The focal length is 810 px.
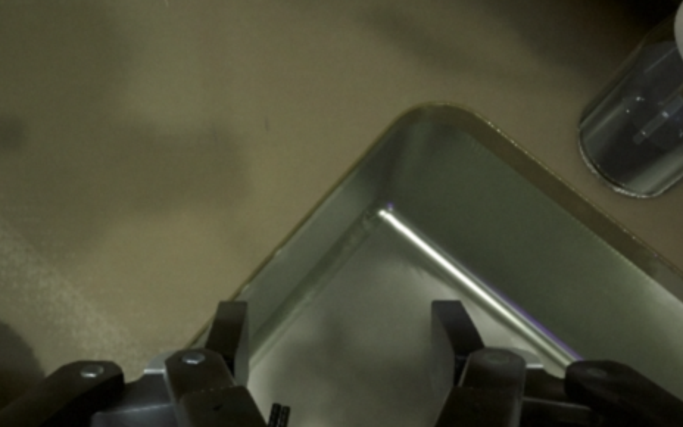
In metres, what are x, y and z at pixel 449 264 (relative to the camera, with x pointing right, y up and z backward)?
(0.077, -0.036, -0.579)

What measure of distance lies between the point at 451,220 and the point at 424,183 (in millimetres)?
33

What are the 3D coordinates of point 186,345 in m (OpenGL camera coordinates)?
(-0.069, -0.058, -0.357)

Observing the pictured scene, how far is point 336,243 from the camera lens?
1.852 ft

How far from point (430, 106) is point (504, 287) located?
0.198m

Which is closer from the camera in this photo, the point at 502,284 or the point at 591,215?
the point at 591,215

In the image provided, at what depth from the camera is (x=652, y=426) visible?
0.137 meters

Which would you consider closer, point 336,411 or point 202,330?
point 202,330

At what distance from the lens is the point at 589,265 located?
479mm

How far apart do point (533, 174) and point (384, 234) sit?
0.582ft

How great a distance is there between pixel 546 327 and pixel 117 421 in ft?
1.493

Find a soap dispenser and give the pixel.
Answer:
(655, 145)

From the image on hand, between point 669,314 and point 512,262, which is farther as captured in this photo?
point 512,262

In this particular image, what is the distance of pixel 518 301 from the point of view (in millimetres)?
567

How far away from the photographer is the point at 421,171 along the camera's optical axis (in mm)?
526

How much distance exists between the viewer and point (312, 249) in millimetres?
508

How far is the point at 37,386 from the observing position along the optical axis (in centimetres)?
14.9

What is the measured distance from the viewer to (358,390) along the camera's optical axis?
546 millimetres
